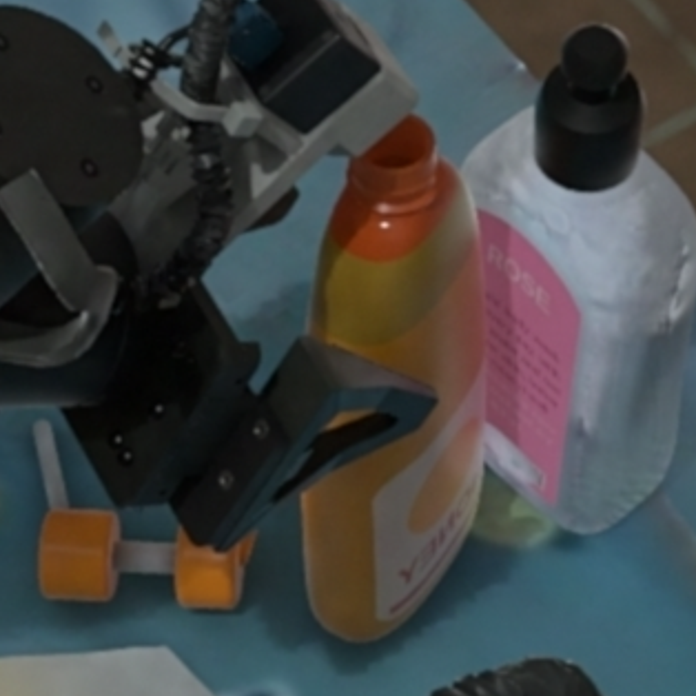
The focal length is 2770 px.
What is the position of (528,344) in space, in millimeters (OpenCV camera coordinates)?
(59, -1, 901)

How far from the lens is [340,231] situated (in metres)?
0.801

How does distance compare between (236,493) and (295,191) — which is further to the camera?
(295,191)

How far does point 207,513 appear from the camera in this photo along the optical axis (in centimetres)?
77.5

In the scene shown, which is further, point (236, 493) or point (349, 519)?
point (349, 519)

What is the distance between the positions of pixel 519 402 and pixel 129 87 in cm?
26.7

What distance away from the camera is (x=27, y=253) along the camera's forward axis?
665mm

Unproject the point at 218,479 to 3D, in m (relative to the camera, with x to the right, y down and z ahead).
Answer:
(-0.036, 0.036, 0.772)

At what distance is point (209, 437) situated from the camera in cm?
76.1

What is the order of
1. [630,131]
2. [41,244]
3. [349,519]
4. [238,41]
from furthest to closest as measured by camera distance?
[349,519]
[630,131]
[238,41]
[41,244]

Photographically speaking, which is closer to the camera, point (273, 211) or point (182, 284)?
point (182, 284)

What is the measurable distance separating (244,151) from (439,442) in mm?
168

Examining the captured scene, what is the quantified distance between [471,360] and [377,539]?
2.62 inches

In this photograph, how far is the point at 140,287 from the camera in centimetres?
73.2

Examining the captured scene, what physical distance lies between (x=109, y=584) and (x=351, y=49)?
0.288 meters

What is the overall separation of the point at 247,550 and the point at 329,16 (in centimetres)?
28.0

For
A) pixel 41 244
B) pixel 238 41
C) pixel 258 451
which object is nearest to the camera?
pixel 41 244

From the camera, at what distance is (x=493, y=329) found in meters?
0.915

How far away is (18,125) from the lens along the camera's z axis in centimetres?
65.1

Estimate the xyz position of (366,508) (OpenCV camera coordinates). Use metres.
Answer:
(0.006, 0.050, 0.876)

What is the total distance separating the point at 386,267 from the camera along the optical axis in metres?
0.799

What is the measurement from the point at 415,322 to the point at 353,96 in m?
0.104

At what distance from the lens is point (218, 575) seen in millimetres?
936
